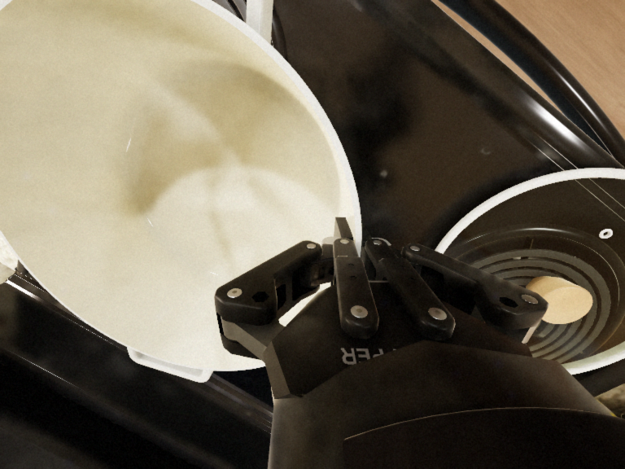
farther from viewpoint the spot at pixel (x=116, y=216) vs the spot at pixel (x=385, y=13): The spot at pixel (x=116, y=216)
distance from the spot at pixel (x=528, y=301) to the spot at pixel (x=116, y=216): 31.3 cm
the spot at pixel (x=466, y=174) distance to camera: 23.5 cm
the spot at pixel (x=528, y=301) depth value: 9.0 cm
estimated 3D distance, the spot at pixel (x=385, y=13) to the spot at pixel (x=466, y=174): 15.7 cm
the spot at pixel (x=359, y=320) depth (from camera): 7.3 cm
more distant: the spot at pixel (x=164, y=337) or the spot at pixel (x=420, y=212): The spot at pixel (x=420, y=212)
d(the spot at pixel (x=420, y=212), the spot at pixel (x=164, y=337)): 27.7 cm
